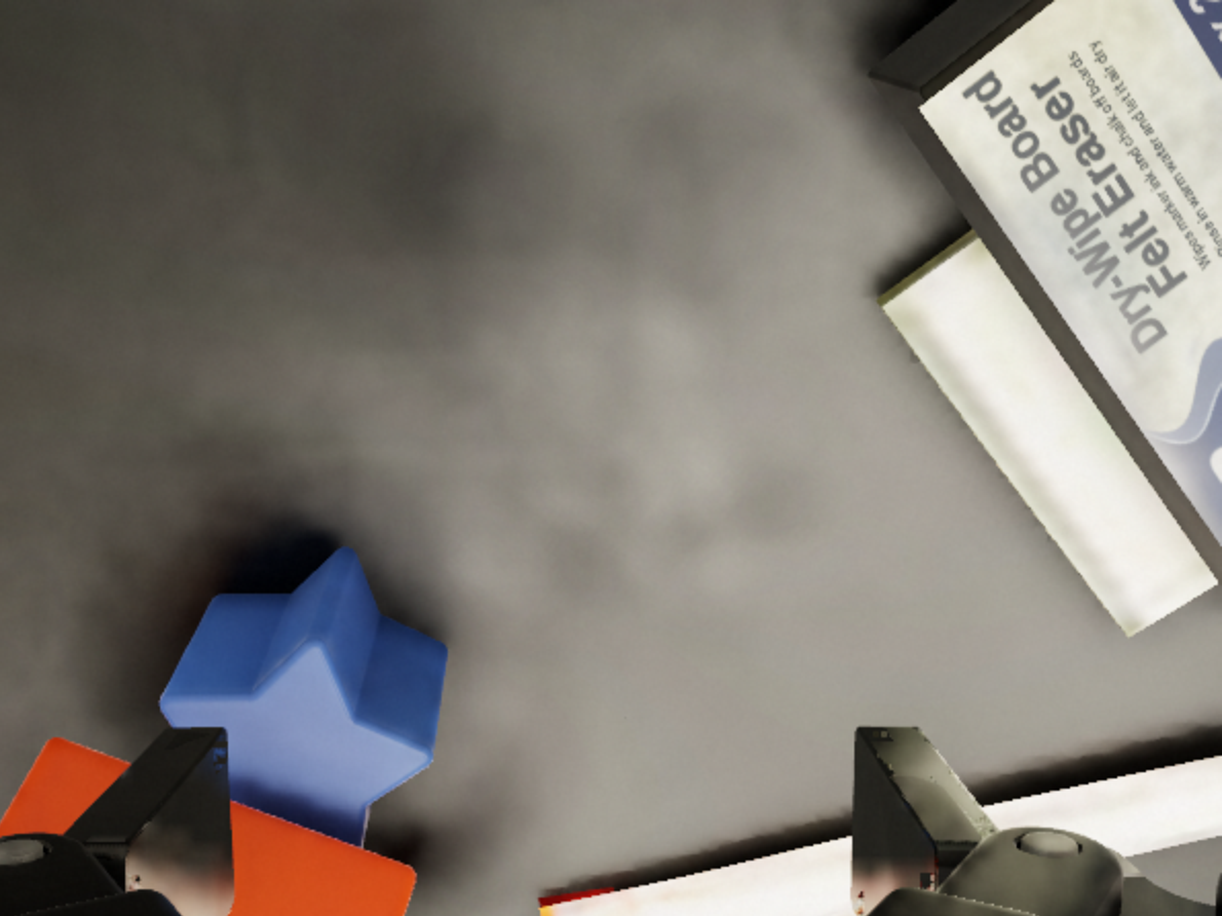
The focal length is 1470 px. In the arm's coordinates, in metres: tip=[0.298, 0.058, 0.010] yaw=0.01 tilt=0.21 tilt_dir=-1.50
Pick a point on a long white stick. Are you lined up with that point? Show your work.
Long white stick: pixel (658, 910)
Where the gripper would land: (543, 520)
Error right in the image ≈ 0.022 m
Error up in the image ≈ -0.077 m
Image right, in the arm's axes = (cos(yaw), sin(yaw)) = (cos(0.01), sin(0.01)) = (1.000, 0.010)
Image up, in the arm's axes = (-sin(yaw), cos(yaw)) = (-0.010, 1.000)
Move = error right × image right + error up × image up = 0.022 × (1.000, 0.010) + (-0.077) × (-0.010, 1.000) = (0.023, -0.077) m
Goal = tip + move = (0.298, 0.058) + (0.023, -0.077) = (0.321, -0.019) m
Length of the move = √(0.023² + (-0.077)²) = 0.080 m
Lined up (within 0.02 m)? 0.080 ≥ 0.02, so no
